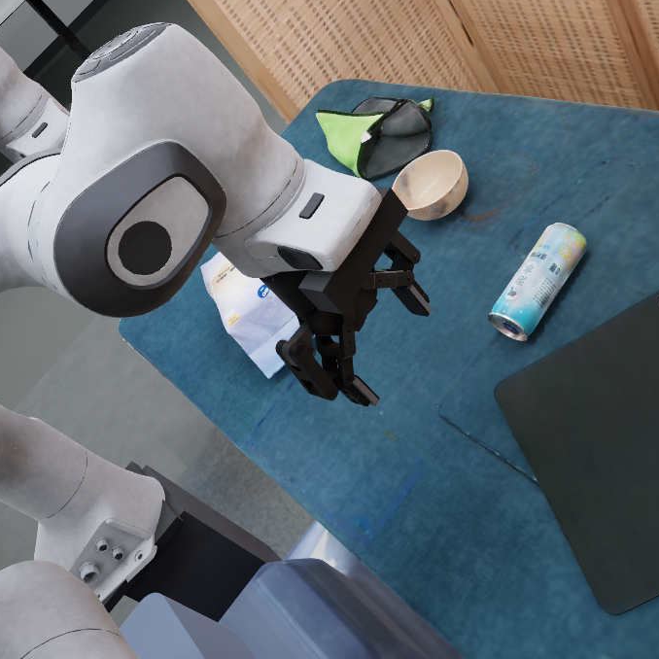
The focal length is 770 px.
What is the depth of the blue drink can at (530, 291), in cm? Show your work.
Actual size ≈ 15.6 cm
Edge pixels: (503, 333), (574, 227)
Size in the image = √((574 - 503)² + (333 - 227)²) = 128 px
Distance from the camera = focal length · actual size / size in the image = 770 · 15.6 / 128 = 93.8 cm
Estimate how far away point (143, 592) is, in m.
1.099
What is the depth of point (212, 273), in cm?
122.6
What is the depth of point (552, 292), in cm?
93.0
